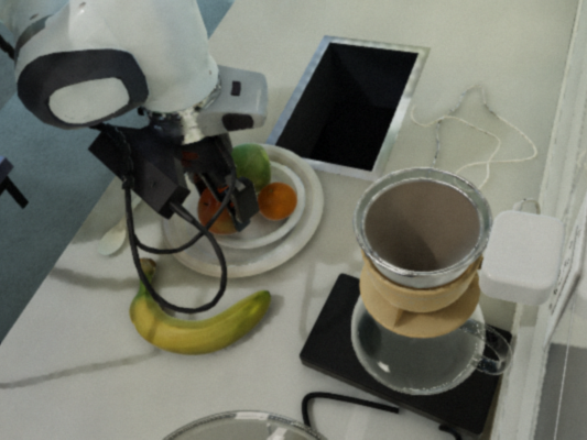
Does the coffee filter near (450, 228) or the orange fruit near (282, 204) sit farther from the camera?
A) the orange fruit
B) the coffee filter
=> A
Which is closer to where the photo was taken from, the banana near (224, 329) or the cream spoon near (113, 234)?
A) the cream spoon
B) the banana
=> B
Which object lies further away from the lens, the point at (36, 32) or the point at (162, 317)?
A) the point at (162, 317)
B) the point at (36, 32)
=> A
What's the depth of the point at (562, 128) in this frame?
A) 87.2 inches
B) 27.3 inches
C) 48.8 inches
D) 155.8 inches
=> B
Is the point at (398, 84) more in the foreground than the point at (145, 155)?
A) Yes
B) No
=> B
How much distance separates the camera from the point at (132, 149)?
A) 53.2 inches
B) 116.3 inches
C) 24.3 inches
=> C
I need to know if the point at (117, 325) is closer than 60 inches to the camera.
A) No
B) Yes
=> B
